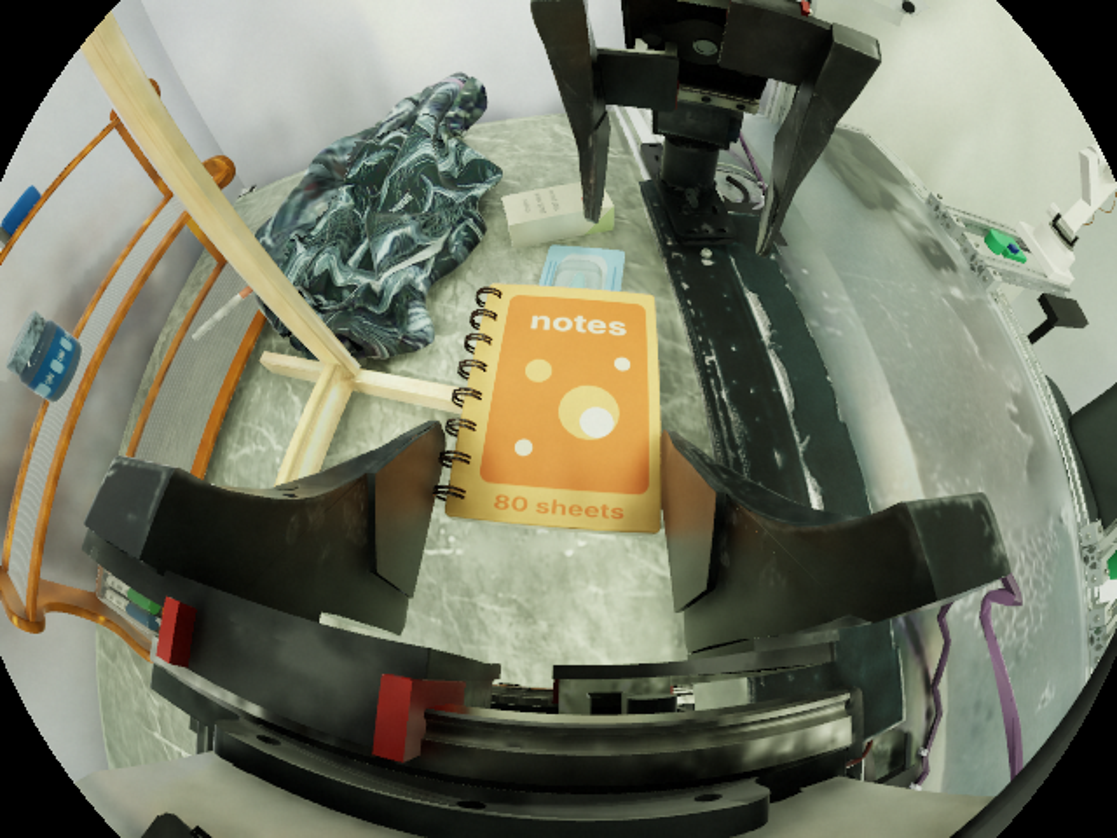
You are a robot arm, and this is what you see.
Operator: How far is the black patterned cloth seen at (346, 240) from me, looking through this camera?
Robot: roughly 35.9 centimeters
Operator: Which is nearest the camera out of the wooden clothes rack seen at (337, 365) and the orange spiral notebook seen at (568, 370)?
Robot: the orange spiral notebook
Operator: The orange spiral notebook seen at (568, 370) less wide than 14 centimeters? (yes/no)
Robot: yes
